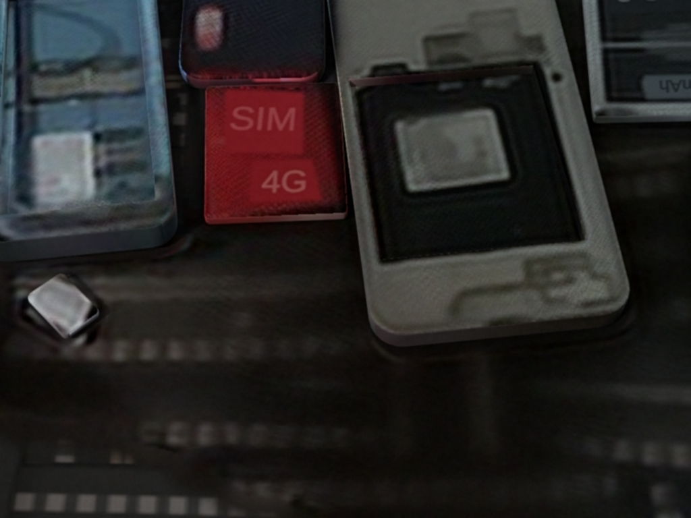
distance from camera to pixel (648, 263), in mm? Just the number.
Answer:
289
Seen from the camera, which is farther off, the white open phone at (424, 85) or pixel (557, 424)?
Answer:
white open phone at (424, 85)
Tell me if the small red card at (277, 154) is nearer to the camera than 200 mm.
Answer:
Nope
